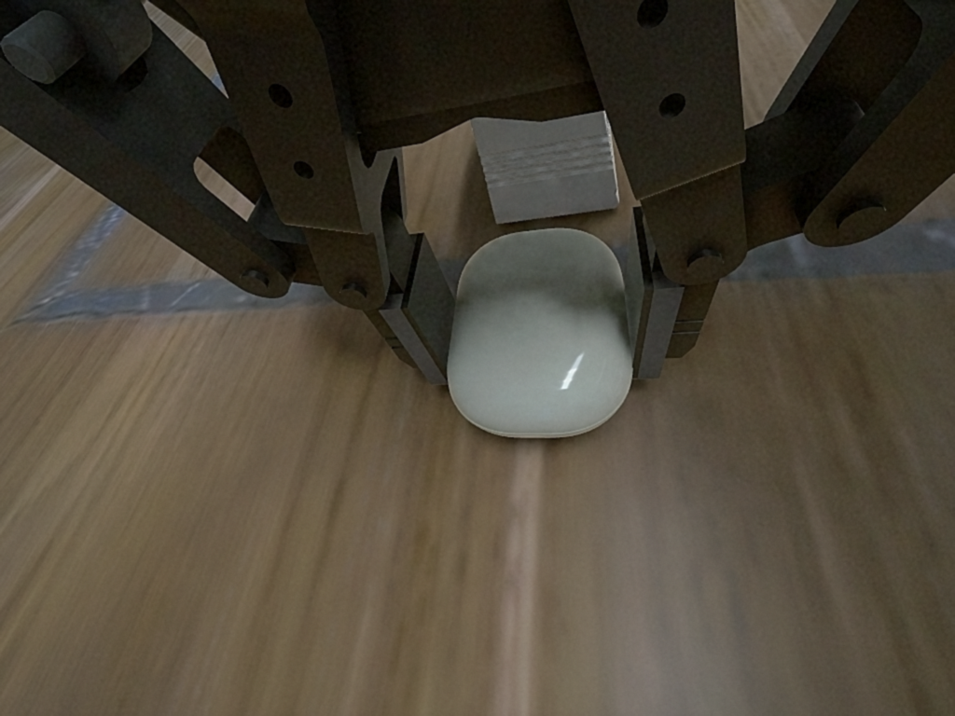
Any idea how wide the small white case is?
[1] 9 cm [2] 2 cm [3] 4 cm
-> 3
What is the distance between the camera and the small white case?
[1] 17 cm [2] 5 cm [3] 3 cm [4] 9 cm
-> 4
